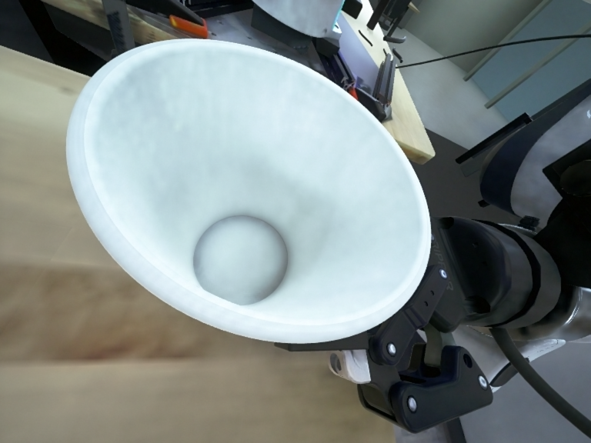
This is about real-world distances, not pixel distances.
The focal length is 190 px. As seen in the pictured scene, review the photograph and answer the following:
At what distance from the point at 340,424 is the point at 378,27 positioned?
1.017 m

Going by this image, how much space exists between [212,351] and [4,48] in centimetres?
26.4

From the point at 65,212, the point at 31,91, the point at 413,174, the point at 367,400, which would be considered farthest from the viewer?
the point at 31,91

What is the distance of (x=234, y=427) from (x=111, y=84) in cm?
14.6

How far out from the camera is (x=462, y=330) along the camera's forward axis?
0.537 feet

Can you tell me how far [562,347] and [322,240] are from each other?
1.259 meters

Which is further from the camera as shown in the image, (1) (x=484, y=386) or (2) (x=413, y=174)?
(1) (x=484, y=386)

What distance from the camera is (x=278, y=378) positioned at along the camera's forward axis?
0.115 meters

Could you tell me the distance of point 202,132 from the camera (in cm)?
7.4

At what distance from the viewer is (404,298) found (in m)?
0.040

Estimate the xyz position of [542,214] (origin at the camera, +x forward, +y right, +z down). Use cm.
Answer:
(17.7, 22.7, -0.7)

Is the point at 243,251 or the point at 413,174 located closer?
the point at 413,174

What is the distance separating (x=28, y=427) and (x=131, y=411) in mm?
34

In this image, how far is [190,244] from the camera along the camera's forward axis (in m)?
0.108

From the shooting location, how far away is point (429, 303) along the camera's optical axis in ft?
0.313

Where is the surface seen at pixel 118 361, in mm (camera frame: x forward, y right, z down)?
(94, -86, 69)

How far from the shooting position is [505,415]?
0.820 meters

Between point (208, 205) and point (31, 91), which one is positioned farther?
point (31, 91)

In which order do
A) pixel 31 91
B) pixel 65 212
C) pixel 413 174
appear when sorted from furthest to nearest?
1. pixel 31 91
2. pixel 65 212
3. pixel 413 174

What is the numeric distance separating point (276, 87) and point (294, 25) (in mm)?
286

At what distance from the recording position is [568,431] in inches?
26.74

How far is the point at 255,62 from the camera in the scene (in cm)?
6.6

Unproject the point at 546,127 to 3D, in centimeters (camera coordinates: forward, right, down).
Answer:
(18.1, 23.6, -8.9)
